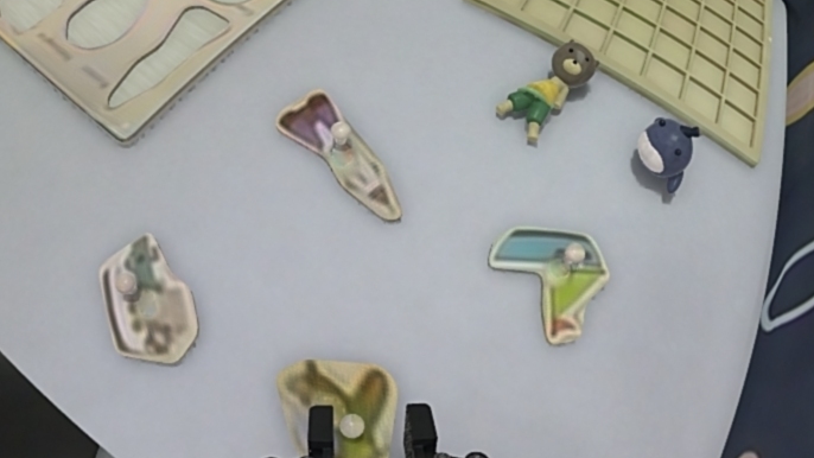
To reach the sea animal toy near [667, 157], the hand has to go right.
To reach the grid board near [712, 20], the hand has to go right.
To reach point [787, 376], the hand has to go right.
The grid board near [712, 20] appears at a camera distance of 319 mm.
